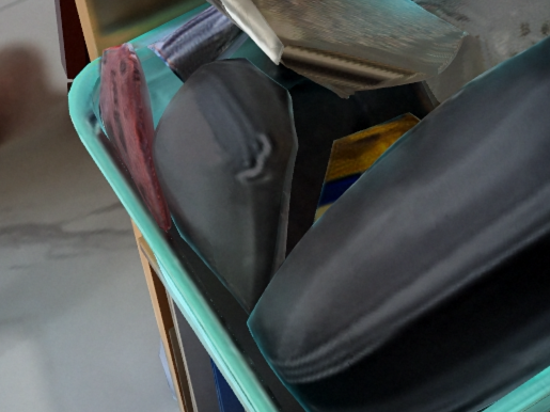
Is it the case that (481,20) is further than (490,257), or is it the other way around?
(481,20)

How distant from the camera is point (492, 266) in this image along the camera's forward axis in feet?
0.824

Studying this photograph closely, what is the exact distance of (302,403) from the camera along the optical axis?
0.936 feet

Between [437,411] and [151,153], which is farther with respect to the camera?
[151,153]

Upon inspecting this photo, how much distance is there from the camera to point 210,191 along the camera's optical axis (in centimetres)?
29.6

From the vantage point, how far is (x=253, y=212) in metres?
0.302

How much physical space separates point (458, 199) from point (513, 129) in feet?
0.078

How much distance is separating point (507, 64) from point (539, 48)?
0.012 meters

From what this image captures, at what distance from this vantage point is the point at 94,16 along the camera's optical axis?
1.041 feet

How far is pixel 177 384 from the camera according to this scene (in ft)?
2.065

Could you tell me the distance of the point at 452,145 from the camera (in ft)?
0.799

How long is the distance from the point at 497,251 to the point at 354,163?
10.2 centimetres

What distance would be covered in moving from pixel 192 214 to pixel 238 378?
0.200ft

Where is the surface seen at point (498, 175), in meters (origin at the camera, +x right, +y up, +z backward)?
(0.060, 0.008, -0.239)

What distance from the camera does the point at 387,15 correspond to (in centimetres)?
28.6

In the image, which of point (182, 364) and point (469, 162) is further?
point (182, 364)

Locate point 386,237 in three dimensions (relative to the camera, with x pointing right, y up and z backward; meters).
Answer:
(0.030, -0.009, -0.240)
